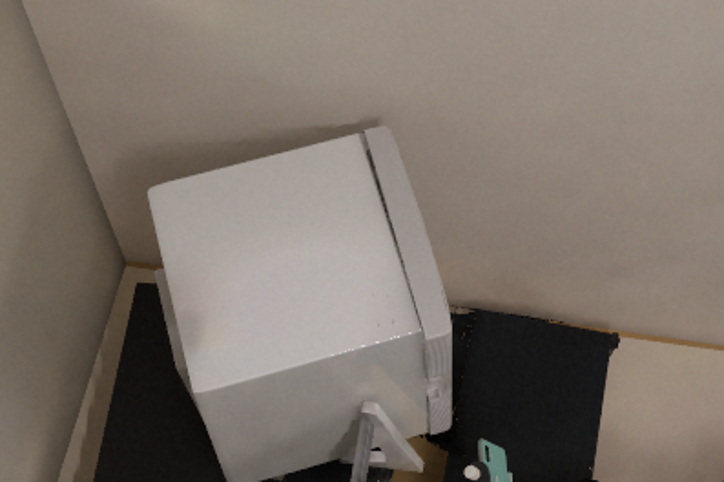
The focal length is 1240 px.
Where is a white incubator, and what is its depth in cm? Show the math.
Location: (323, 256)
Edges: (169, 343), (438, 272)
Span in the image = sqrt((438 - 169)^2 + (343 - 272)^2) = 278 px
Real span ≈ 41.2 cm
Depth = focal length * real span / span in the image = 1240 * 41.2 / 278 = 183.8 cm
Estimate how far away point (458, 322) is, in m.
2.230
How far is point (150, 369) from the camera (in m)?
2.190
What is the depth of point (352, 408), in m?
1.889
